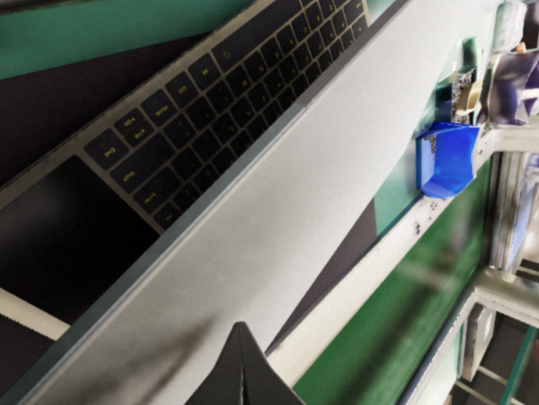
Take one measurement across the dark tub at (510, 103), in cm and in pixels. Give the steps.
True size: about 14.0 cm
Opposite edges: (514, 54), (514, 124)
Size in the image = 124 - 54 = 70 px
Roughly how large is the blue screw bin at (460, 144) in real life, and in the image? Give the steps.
True size: about 11.7 cm
Opposite edges: (449, 198), (450, 122)
Size in the image = sqrt((450 - 449)^2 + (198 - 122)^2) = 76 px
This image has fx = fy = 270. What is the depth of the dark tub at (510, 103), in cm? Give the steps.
Depth = focal length * true size / size in the image = 270 * 14.0 / 70 = 54.0 cm
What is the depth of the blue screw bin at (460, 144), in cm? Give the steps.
Depth = focal length * true size / size in the image = 270 * 11.7 / 76 = 41.6 cm
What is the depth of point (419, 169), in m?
0.429
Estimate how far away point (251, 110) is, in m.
0.201
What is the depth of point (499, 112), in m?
0.553
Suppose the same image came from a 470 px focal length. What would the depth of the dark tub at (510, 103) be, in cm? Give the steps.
Depth = focal length * true size / size in the image = 470 * 14.0 / 70 = 94.0 cm
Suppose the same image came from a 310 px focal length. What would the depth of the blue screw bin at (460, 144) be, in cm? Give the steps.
Depth = focal length * true size / size in the image = 310 * 11.7 / 76 = 47.7 cm
